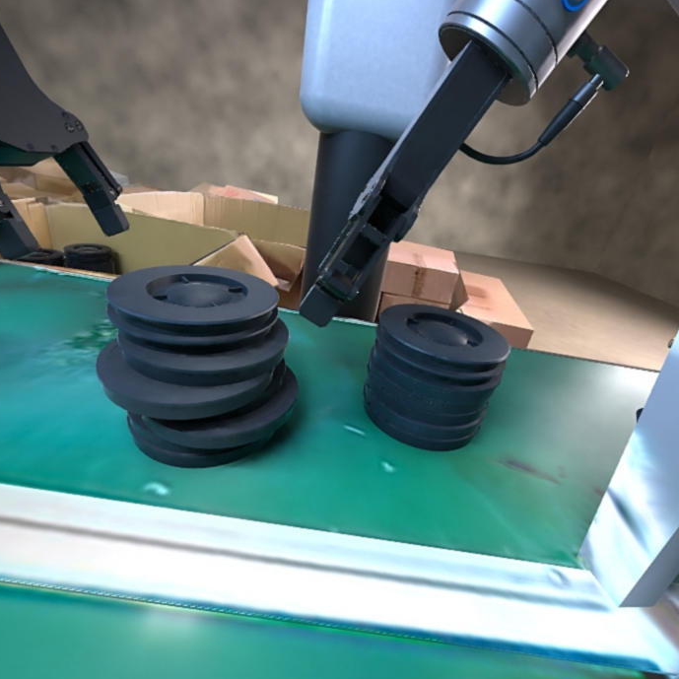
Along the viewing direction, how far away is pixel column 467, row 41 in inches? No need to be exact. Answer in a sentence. The depth is 6 inches.
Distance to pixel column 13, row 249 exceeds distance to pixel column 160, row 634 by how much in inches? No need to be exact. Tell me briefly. Approximately 1 inch.
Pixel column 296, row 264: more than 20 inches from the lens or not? Yes
